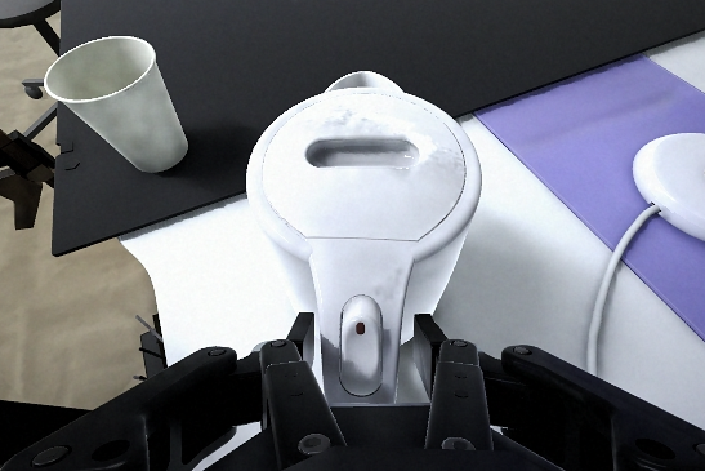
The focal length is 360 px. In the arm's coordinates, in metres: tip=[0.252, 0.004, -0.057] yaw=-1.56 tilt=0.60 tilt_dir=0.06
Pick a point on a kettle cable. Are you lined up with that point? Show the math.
Kettle cable: pixel (594, 334)
Going straight down, the gripper lands at: (364, 341)
Gap right in the image: about 0.176 m
Gap up in the image: about 0.028 m
Image right, in the arm's axes = (cos(yaw), sin(yaw)) = (cos(-1.56), sin(-1.56)) = (0.011, -1.000)
Image up, in the arm's axes = (-sin(yaw), cos(yaw)) = (1.000, 0.011)
Move = gap right * image right + gap up * image up = 0.176 * (0.011, -1.000) + 0.028 * (1.000, 0.011) = (0.030, -0.176) m
New position = tip + move = (0.252, 0.004) + (0.030, -0.176) = (0.282, -0.172) m
Distance to move = sqrt(0.030^2 + (-0.176)^2) = 0.179 m
Lined up (within 0.02 m)? 0.179 >= 0.02, so no
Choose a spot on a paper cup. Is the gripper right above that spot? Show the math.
Paper cup: pixel (128, 102)
Going straight down, the gripper lands at: (364, 341)
Gap right in the image: about -0.196 m
Gap up in the image: about 0.198 m
Image right, in the arm's axes = (cos(yaw), sin(yaw)) = (cos(-1.56), sin(-1.56)) = (0.011, -1.000)
Image up, in the arm's axes = (-sin(yaw), cos(yaw)) = (1.000, 0.011)
Move = gap right * image right + gap up * image up = -0.196 * (0.011, -1.000) + 0.198 * (1.000, 0.011) = (0.196, 0.198) m
New position = tip + move = (0.252, 0.004) + (0.196, 0.198) = (0.448, 0.202) m
Distance to move = sqrt(0.196^2 + 0.198^2) = 0.279 m
Lined up (within 0.02 m)? 0.279 >= 0.02, so no
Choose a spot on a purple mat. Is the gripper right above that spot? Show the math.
Purple mat: pixel (598, 129)
Going straight down, the gripper lands at: (364, 341)
Gap right in the image: about 0.268 m
Gap up in the image: about 0.256 m
Image right, in the arm's axes = (cos(yaw), sin(yaw)) = (cos(-1.56), sin(-1.56)) = (0.011, -1.000)
Image up, in the arm's axes = (-sin(yaw), cos(yaw)) = (1.000, 0.011)
Move = gap right * image right + gap up * image up = 0.268 * (0.011, -1.000) + 0.256 * (1.000, 0.011) = (0.259, -0.265) m
New position = tip + move = (0.252, 0.004) + (0.259, -0.265) = (0.511, -0.261) m
Distance to move = sqrt(0.259^2 + (-0.265)^2) = 0.371 m
Lined up (within 0.02 m)? 0.371 >= 0.02, so no
